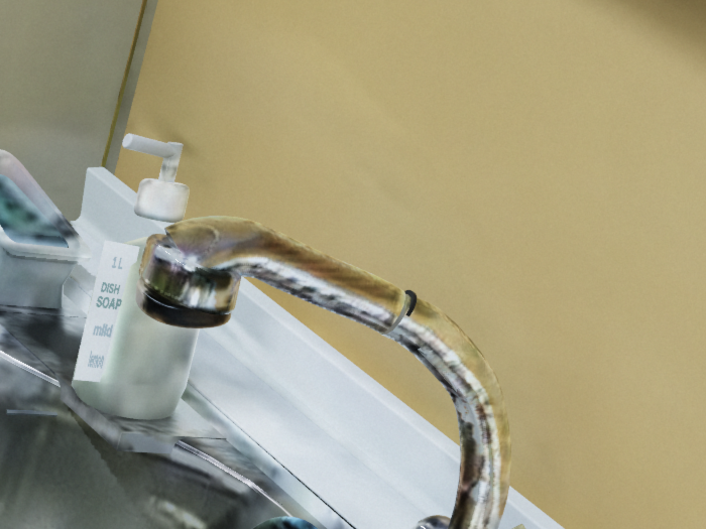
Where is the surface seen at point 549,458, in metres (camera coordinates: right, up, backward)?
(0.132, -0.131, -2.813)

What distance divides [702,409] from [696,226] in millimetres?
119

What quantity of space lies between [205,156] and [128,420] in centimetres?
32.9

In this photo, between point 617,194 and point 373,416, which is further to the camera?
point 373,416

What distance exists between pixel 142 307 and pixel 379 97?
0.539 m

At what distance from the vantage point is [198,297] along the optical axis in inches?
98.92

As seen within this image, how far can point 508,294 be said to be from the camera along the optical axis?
2.866 m

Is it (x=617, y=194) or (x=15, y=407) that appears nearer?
(x=617, y=194)

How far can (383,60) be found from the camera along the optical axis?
301.9 cm

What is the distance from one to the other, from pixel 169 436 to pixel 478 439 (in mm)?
388

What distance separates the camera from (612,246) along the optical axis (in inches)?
109.03

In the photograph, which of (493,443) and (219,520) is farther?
(219,520)

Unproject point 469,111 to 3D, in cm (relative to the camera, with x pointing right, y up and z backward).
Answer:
(8.1, 10.7, -292.2)

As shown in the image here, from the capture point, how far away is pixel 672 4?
2733mm

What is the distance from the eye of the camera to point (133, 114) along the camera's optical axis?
3321 millimetres

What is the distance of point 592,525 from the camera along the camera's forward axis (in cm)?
276.7

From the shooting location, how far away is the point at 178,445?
2.956 metres
